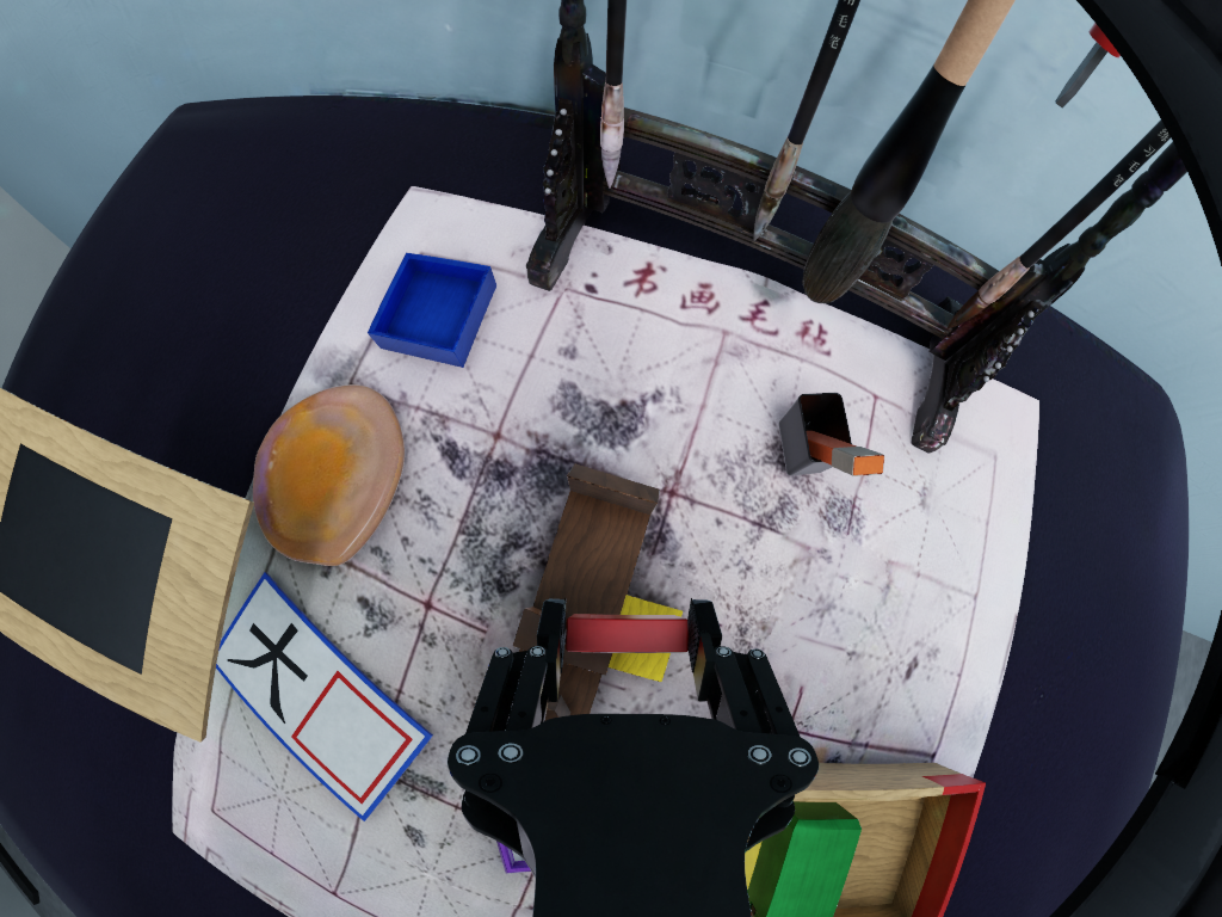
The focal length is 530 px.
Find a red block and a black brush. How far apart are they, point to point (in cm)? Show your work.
Red block: pixel (585, 640), depth ≈ 17.4 cm
Black brush: pixel (613, 130), depth ≈ 22.0 cm
Difference in the image plane ≈ 21.8 cm
Depth difference = 22.0 − 17.4 = 4.6 cm
Distance = √(difference in the image plane² + depth difference²) = √(21.8² + 4.6²) = 22.3 cm
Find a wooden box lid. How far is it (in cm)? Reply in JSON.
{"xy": [164, 557], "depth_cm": 13.7}
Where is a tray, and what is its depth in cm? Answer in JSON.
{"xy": [425, 299], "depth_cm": 30.2}
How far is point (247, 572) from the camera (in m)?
0.264
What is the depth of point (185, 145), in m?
0.371
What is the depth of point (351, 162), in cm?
34.9
